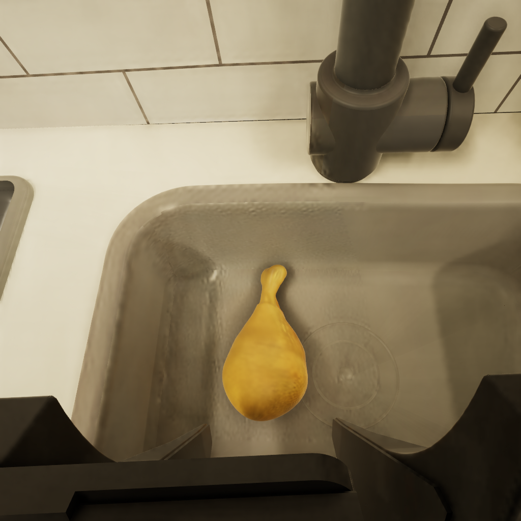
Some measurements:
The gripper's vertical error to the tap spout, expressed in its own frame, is one hundred forty millimetres up.
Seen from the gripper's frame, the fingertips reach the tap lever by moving eighty millimetres to the right, one hundred twenty-seven millimetres up and fifty-one millimetres forward.
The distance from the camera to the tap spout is one hundred twenty-six millimetres.
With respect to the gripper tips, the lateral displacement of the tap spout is thirty-three millimetres to the right.
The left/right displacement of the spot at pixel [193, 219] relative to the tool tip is forty millimetres to the left.
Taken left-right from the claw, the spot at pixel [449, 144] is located eighty millimetres to the right.
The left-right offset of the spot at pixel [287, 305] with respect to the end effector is fourteen millimetres to the right.
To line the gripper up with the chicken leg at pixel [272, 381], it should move two millimetres to the right and five millimetres up.
